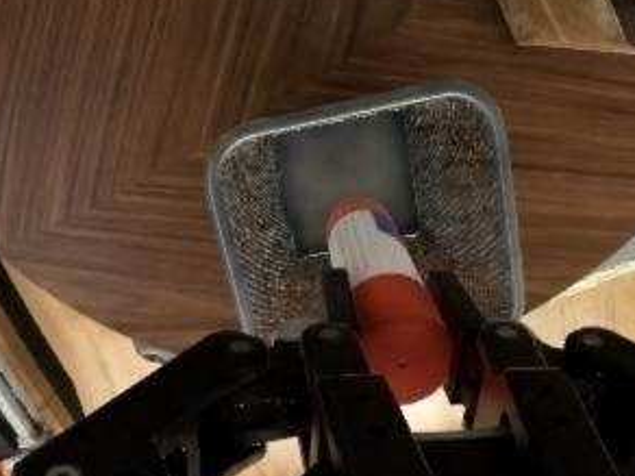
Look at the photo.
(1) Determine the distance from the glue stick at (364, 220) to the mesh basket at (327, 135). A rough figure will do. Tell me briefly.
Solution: It comes to 10 centimeters.
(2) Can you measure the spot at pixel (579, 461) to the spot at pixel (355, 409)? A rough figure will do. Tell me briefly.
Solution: Best guess: 4 centimeters.
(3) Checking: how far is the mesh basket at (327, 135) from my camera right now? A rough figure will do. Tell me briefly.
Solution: 29 centimeters.
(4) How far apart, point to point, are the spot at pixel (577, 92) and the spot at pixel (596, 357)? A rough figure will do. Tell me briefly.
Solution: Roughly 22 centimeters in a straight line.
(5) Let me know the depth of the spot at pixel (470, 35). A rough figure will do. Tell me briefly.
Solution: Its depth is about 28 centimeters.
